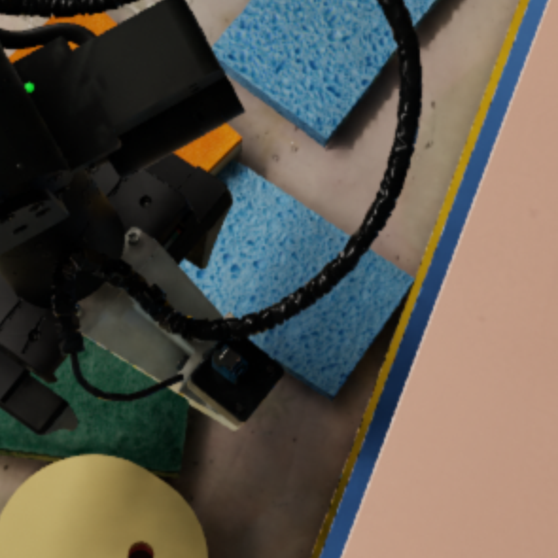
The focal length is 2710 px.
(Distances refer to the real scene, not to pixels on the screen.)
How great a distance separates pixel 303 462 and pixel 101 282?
232mm

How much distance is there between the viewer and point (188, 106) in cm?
109.5

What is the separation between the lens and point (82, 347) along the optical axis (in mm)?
1101

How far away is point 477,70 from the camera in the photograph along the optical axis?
1416mm

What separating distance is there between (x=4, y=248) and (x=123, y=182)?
0.136m

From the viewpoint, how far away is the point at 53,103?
107.7 centimetres

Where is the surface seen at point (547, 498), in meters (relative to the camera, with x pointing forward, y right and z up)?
(0.958, 0.095, -0.078)

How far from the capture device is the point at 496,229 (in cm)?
97.7

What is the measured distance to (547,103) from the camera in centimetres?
98.8

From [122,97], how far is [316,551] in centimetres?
34.9

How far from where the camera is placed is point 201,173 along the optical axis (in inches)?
47.67

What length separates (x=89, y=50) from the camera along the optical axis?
1079mm

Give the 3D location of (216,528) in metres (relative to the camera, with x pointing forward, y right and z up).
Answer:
(1.356, -0.031, -0.125)

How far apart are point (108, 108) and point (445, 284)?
17.7cm
